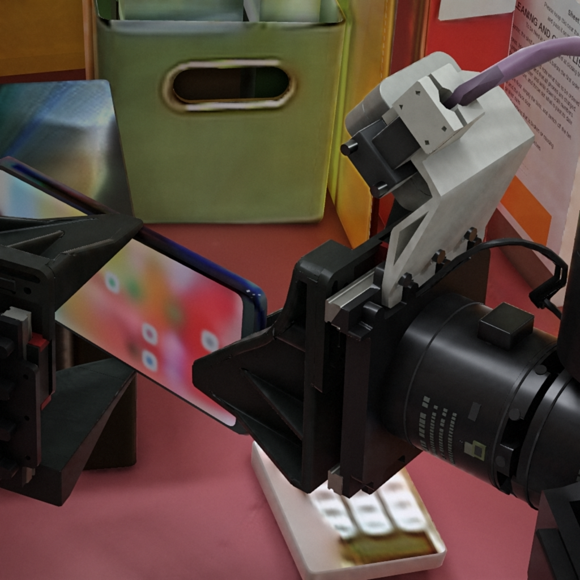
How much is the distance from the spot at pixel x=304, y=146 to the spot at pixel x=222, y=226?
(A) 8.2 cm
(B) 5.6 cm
A
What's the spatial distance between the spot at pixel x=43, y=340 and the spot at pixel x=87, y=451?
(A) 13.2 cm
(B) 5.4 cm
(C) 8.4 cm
C
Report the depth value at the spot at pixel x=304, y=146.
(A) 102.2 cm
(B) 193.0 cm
A
